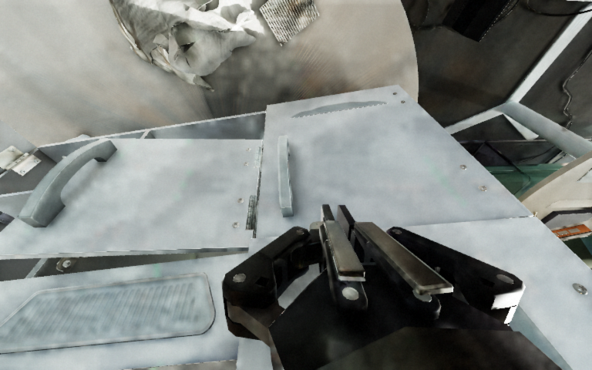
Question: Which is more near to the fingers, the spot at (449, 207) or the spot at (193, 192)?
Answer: The spot at (449, 207) sits closer.

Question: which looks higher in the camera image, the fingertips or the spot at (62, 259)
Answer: In the camera image, the fingertips appear higher than the spot at (62, 259).

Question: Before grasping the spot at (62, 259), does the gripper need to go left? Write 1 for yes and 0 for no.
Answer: 1

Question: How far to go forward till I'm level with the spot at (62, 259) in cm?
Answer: 4.1 cm from the fingertips.

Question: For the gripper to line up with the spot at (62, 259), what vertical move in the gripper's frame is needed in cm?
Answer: Should be 7.6 cm down.

